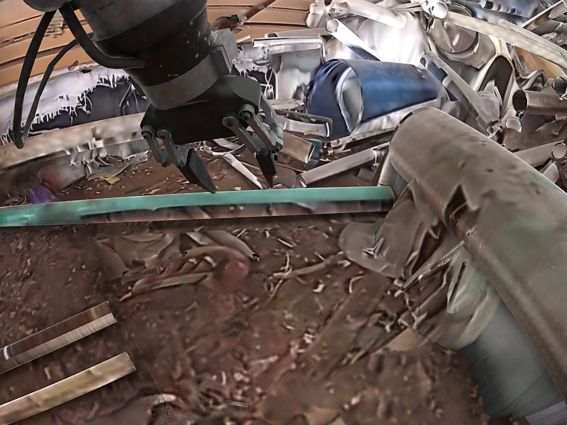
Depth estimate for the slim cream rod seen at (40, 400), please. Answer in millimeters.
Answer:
142
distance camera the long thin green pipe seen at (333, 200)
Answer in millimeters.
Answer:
332
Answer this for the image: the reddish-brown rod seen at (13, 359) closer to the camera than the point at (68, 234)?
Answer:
Yep
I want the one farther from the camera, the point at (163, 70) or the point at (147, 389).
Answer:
point at (147, 389)
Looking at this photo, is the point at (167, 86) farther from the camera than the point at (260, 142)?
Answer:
Nope
